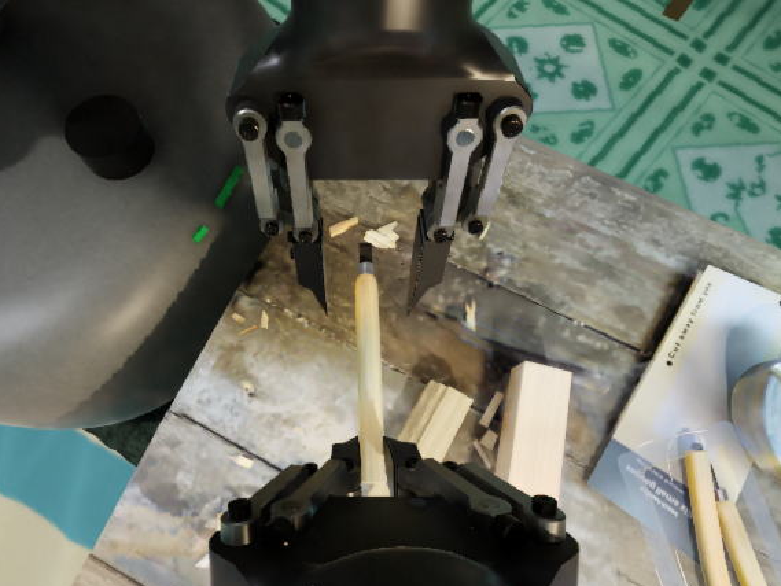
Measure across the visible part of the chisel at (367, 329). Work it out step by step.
True size ≈ 12.6 cm
Opposite edges: (364, 243), (373, 484)
Size in the image = sqrt((373 - 364)^2 + (484 - 243)^2) = 241 px
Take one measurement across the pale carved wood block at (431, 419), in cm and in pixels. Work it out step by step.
True size ≈ 3.2 cm
Opposite edges: (413, 410), (455, 432)
Size in the image = sqrt((455 - 413)^2 + (432 - 410)^2) = 47 px
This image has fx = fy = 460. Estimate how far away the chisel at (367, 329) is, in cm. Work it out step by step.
Distance = focal length * true size / size in the image = 460 * 12.6 / 241 = 24.0 cm
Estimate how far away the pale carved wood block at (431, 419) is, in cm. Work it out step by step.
Distance = focal length * true size / size in the image = 460 * 3.2 / 47 = 31.3 cm
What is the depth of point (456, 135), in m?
0.139
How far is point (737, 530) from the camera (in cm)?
29.2
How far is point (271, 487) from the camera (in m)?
0.133
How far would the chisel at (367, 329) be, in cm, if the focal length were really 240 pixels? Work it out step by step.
Distance = focal length * true size / size in the image = 240 * 12.6 / 241 = 12.5 cm
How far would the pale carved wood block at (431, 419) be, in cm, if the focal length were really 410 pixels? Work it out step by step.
Distance = focal length * true size / size in the image = 410 * 3.2 / 47 = 27.9 cm
